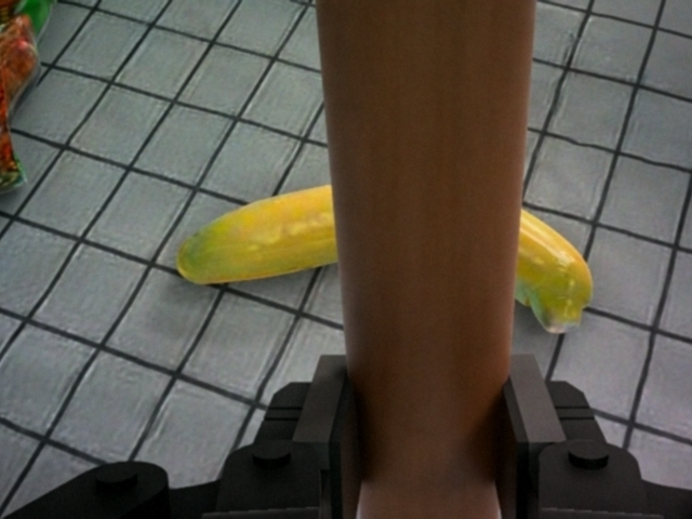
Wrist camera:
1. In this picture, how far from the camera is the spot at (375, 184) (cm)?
The distance from the camera to the spot at (375, 184) is 11.2 cm.
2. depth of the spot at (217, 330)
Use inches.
The z-distance from the camera to the spot at (217, 330) is 16.4 in.
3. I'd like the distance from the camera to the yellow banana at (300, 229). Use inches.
The yellow banana at (300, 229) appears at a camera distance of 16.2 in.
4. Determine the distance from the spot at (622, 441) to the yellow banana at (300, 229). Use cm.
Between the spot at (622, 441) and the yellow banana at (300, 229), the distance is 16.5 cm.
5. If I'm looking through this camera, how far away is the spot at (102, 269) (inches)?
The depth of the spot at (102, 269) is 17.2 in.
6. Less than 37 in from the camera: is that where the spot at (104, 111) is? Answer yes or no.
yes
